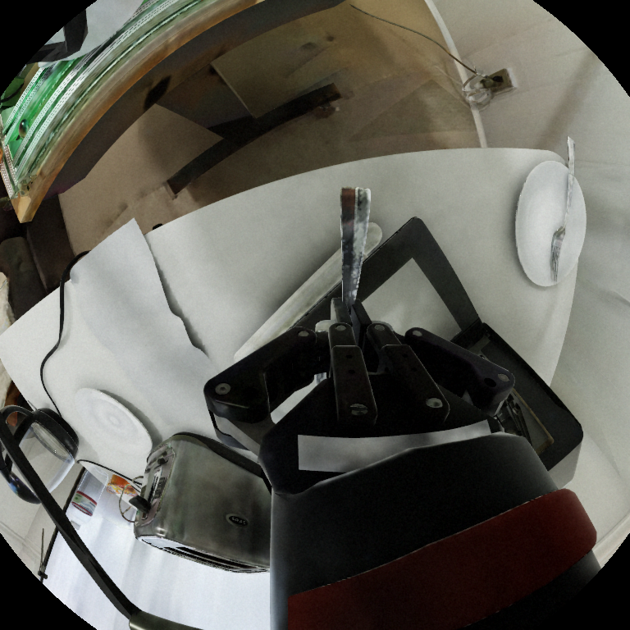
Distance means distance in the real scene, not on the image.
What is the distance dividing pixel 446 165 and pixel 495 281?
0.513 feet

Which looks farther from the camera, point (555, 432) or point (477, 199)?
point (477, 199)

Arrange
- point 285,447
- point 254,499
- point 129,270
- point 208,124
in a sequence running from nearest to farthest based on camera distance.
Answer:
point 285,447 → point 129,270 → point 254,499 → point 208,124

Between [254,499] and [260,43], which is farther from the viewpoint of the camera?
[260,43]

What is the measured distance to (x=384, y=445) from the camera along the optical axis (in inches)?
2.52

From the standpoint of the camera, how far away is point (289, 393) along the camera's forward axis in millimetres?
115

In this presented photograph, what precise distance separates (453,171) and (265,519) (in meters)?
0.540

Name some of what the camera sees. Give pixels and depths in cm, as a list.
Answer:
- white paper towel [108,303]: 25.9 cm
- water bottle [91,486]: 39.0 cm
- white plate [550,198]: 22.2 cm
- silver toaster [211,527]: 25.7 cm

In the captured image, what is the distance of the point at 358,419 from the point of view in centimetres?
6.8

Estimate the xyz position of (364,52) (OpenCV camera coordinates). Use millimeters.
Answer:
(190, -1004, 636)

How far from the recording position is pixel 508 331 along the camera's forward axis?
31.1cm

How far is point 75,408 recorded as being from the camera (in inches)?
13.84

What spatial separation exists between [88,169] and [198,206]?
641 mm

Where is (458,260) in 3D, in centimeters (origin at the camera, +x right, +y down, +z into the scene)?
(16.1, -6.1, 26.3)

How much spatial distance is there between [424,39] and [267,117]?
30.61 inches

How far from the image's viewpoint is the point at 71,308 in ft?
0.859

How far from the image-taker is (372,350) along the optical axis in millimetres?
127

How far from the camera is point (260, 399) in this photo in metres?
0.080
